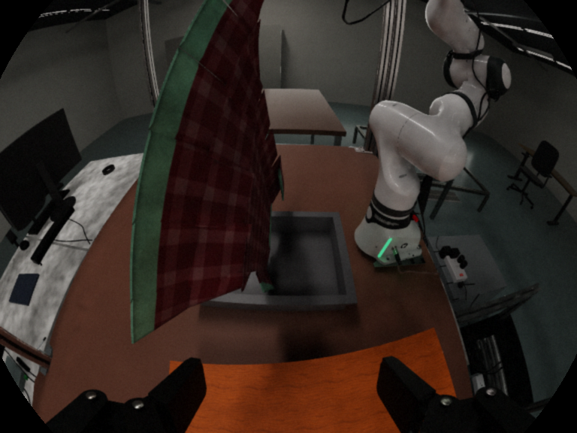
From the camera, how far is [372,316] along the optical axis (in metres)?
0.47

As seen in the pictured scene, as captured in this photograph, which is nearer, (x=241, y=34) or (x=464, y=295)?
(x=241, y=34)

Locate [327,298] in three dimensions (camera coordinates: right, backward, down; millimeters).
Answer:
(84, -442, 174)

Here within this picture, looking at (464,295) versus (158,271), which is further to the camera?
(464,295)

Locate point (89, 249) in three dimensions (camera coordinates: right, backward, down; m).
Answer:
(-0.741, -0.579, 0.122)

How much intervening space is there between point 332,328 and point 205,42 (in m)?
0.55

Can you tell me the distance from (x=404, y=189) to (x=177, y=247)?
450 mm

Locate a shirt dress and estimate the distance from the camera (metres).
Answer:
(208,238), 0.221 metres

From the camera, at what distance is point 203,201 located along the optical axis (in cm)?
20.4

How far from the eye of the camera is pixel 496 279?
81.2cm

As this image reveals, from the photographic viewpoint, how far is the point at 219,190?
0.22m

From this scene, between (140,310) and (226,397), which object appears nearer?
(140,310)

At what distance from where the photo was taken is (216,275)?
0.23 metres

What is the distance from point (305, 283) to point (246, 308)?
16.0 cm

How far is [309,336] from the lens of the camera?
0.44 m

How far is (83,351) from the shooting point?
0.33m

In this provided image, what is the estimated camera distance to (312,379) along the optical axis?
29.8 centimetres

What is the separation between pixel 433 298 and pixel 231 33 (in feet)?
2.31
